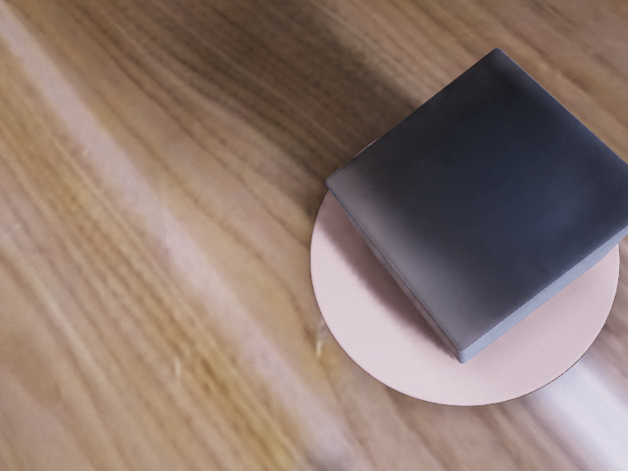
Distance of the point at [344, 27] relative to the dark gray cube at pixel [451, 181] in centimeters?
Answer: 11.5
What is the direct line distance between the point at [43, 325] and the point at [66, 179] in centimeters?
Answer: 6.1
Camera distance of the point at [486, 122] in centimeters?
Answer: 12.9
